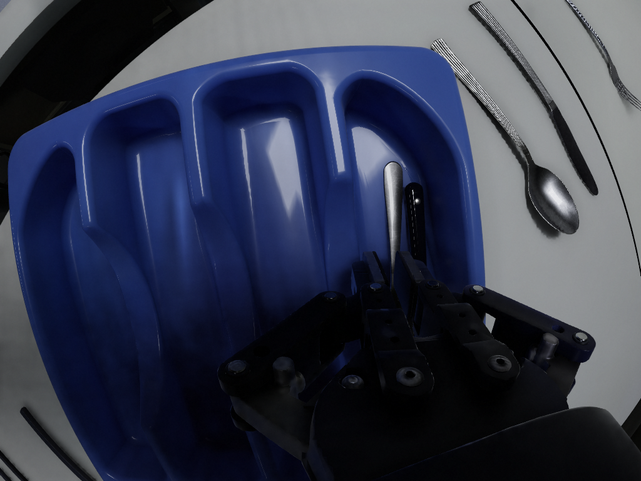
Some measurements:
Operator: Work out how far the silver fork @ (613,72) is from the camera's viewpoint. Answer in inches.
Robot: Roughly 7.9 inches
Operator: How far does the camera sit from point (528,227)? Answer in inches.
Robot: Roughly 8.0 inches
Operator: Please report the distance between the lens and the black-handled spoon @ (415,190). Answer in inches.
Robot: Roughly 7.1 inches
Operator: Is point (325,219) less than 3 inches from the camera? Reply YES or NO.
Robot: NO
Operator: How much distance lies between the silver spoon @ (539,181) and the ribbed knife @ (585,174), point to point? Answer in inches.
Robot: Roughly 2.8 inches
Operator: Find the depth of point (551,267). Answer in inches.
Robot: Roughly 8.2 inches
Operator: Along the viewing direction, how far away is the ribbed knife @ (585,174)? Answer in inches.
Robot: Roughly 8.0 inches
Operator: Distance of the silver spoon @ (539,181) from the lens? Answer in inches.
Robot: Roughly 7.8 inches
